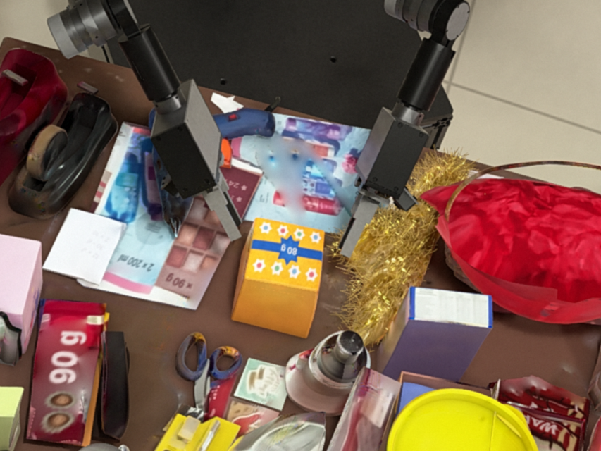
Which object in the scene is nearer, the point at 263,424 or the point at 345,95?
the point at 263,424

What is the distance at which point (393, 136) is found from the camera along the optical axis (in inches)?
74.88

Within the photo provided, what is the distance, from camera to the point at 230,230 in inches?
77.49

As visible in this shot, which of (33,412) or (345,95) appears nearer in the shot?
(33,412)

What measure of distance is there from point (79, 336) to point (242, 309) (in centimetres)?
19.9

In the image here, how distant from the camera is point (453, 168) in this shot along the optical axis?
2183 mm

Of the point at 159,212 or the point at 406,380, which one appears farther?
the point at 159,212

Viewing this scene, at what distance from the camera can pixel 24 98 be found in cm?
215.9

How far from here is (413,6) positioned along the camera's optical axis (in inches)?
76.87

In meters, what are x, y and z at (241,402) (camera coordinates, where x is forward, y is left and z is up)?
(1.995, 0.071, -0.211)

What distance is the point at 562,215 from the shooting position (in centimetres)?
207.3

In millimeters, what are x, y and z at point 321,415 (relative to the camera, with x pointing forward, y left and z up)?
(1904, -24, -216)

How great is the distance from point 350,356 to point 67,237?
0.428 m

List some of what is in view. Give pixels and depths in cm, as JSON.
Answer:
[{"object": "white paper note", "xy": [90, 245], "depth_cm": 206.4}, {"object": "red tape dispenser", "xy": [3, 141], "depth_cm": 206.9}, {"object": "orange gift box", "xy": [278, 317], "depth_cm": 202.5}, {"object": "black tape dispenser", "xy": [69, 165], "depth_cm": 206.9}]

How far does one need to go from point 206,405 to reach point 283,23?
905 millimetres

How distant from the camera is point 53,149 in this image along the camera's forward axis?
205.3cm

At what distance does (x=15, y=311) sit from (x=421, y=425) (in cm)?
48.1

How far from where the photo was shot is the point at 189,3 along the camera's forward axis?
2.690m
